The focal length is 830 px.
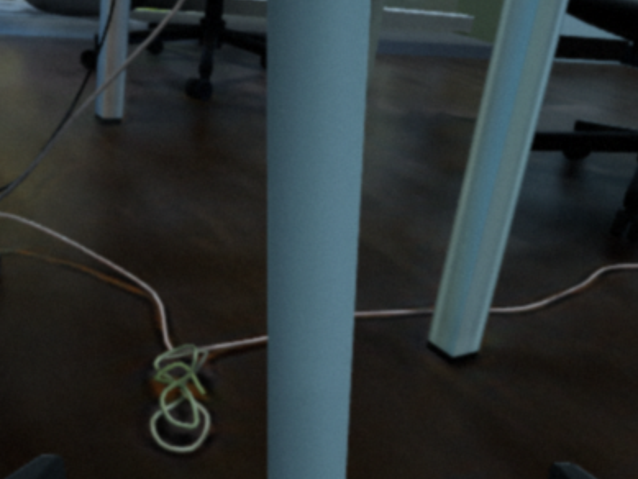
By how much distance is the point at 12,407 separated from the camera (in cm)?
83.8

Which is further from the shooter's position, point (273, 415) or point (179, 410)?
point (179, 410)

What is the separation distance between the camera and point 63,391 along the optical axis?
0.880 meters

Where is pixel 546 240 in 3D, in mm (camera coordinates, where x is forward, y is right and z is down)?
(1602, 434, 2)

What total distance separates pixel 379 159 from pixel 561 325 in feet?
2.680

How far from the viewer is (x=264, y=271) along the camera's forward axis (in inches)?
49.56

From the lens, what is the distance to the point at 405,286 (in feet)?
4.233

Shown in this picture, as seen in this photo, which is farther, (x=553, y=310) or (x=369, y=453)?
(x=553, y=310)

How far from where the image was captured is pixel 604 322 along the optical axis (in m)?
1.279

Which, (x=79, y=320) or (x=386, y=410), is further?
(x=79, y=320)

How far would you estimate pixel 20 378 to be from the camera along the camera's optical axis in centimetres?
89.0

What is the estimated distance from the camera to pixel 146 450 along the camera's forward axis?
809 millimetres

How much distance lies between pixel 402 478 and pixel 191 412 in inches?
9.15

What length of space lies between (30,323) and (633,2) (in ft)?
4.421

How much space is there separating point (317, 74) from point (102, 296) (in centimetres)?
101.3

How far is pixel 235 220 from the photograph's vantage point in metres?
1.443

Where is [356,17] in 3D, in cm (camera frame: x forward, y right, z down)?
(13.3, 0.6, -3.5)
